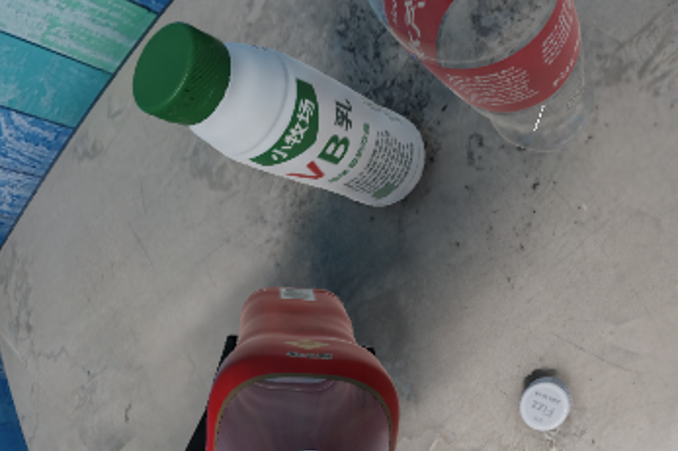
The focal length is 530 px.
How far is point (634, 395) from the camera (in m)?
0.239
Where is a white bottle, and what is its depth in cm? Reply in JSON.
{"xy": [297, 116], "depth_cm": 23.4}
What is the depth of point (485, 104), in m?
0.211
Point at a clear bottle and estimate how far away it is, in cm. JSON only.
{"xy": [503, 24], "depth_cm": 14.9}
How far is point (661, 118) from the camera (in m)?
0.257
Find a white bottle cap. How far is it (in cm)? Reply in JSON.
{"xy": [550, 412], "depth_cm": 25.5}
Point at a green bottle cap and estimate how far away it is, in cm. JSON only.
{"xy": [169, 86], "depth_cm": 19.8}
